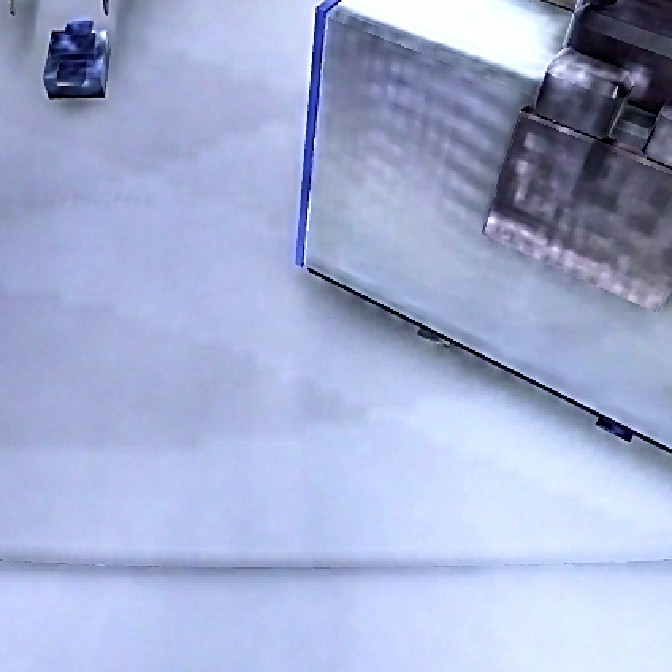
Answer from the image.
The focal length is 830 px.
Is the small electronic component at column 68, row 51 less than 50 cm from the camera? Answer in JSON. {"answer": true}
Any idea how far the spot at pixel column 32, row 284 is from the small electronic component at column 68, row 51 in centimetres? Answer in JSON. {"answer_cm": 9.1}
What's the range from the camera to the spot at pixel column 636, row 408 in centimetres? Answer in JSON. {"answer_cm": 18.7}
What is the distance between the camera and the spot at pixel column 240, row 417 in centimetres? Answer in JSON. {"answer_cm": 21.0}
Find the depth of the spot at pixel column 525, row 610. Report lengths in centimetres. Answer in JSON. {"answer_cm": 18.9}
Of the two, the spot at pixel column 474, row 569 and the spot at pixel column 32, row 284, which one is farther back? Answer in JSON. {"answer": "spot at pixel column 32, row 284"}
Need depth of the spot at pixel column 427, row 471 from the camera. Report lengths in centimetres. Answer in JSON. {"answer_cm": 20.5}
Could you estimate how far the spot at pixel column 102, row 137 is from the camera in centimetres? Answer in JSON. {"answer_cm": 26.7}
